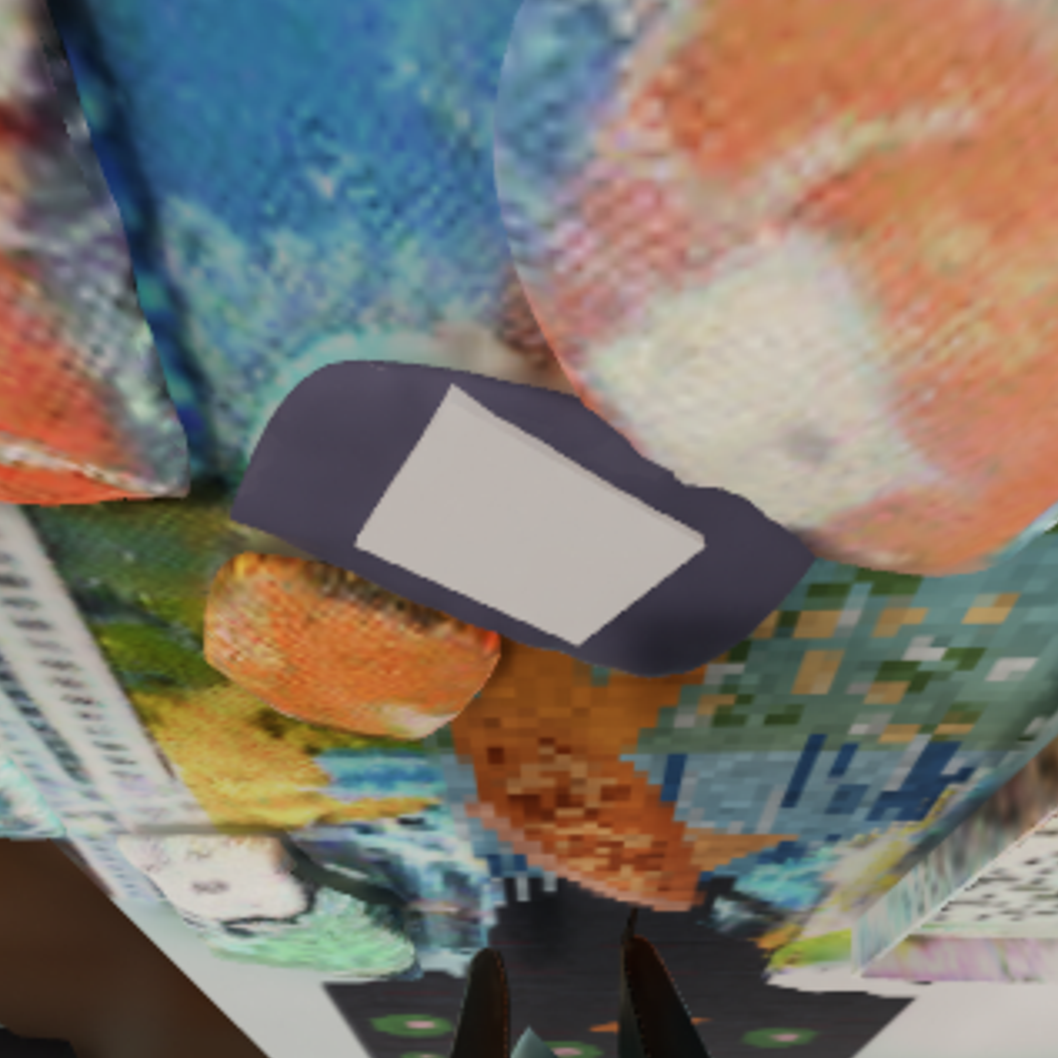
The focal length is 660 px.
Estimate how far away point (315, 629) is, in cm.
7.1
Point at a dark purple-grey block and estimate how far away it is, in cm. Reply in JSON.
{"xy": [485, 549], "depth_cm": 6.2}
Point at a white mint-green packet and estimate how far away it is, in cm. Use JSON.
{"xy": [245, 926], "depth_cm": 12.3}
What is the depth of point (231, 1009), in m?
0.177
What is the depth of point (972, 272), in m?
0.046
